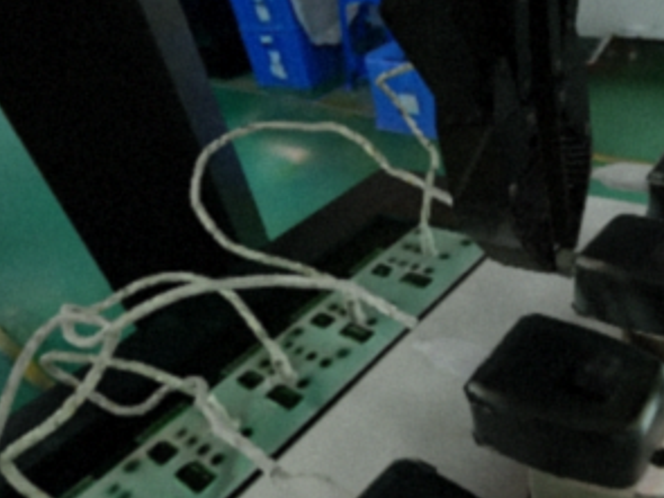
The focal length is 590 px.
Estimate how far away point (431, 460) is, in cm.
22.2
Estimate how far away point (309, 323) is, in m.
0.314
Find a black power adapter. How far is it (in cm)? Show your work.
Position in the image: (536, 411)
Endpoints: (473, 372), (663, 429)
Apparent span = sqrt((663 - 473)**2 + (429 - 372)**2) = 198 px
Actual span ~ 5.6 cm
Depth = focal length * actual span / apparent span = 590 * 5.6 / 198 = 16.7 cm
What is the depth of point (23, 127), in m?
0.514
